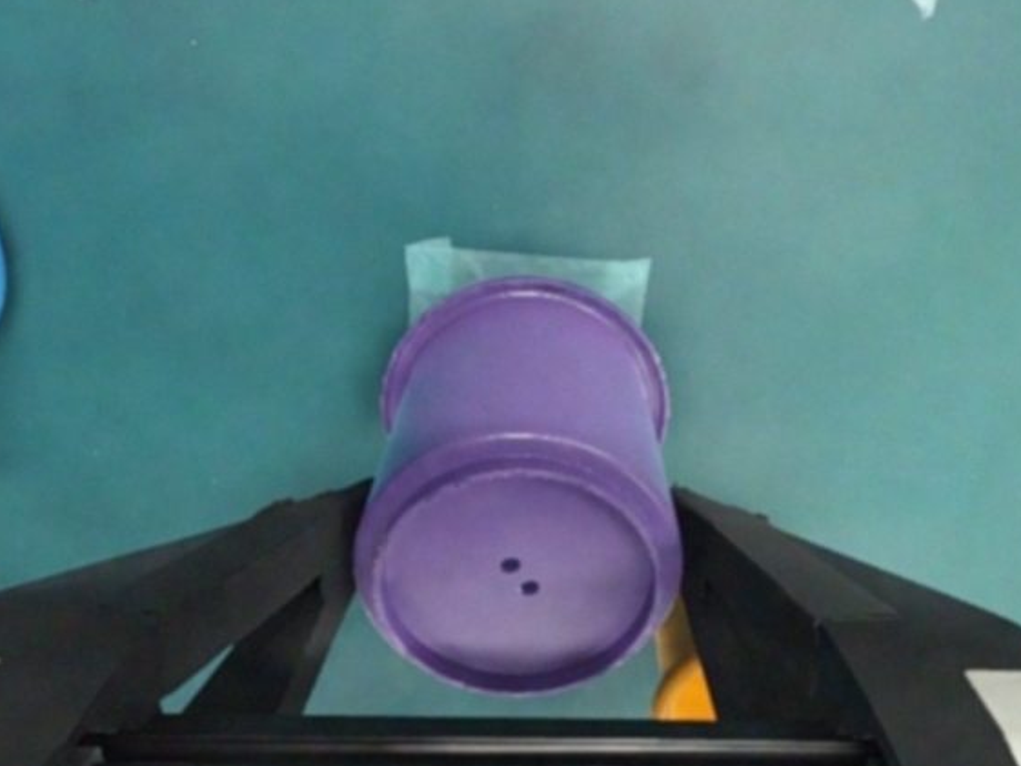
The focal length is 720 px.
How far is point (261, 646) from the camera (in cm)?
12.5
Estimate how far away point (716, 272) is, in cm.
19.9
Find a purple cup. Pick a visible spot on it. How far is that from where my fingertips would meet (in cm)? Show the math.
Where the fingertips would meet: pixel (524, 499), depth ~ 16.0 cm
Purple cup: pixel (526, 412), depth ~ 12.5 cm
Ahead = object depth - fingertip depth = 12.5 - 16.0 = -3.5 cm
Right of the fingertips ~ 0.3 cm
Down from the fingertips ~ -2.1 cm
Total distance = sqrt(ahead**2 + right**2 + down**2) = sqrt((-3.5)**2 + 0.3**2 + (-2.1)**2) = 4.1 cm
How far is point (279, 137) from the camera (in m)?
0.182
